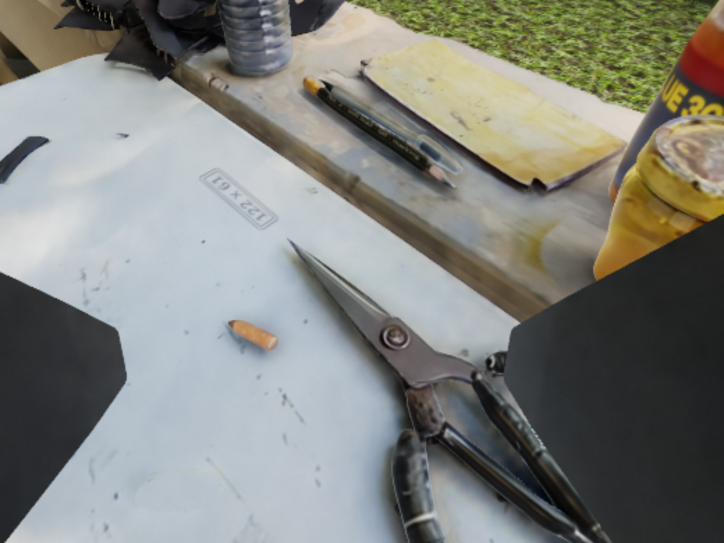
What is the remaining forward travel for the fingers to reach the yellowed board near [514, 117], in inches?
10.7 inches.
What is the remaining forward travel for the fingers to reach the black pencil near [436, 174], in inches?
8.6 inches.
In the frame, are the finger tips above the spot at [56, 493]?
Yes.
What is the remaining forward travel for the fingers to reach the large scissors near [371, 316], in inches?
5.1 inches.
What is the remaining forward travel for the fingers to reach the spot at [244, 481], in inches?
2.8 inches.
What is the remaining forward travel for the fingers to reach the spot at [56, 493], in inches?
2.8 inches.
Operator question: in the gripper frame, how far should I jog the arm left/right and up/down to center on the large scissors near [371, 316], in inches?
Right 1.0 inches; down 2.4 inches.
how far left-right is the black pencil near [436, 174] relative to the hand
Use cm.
Right 7.3 centimetres.
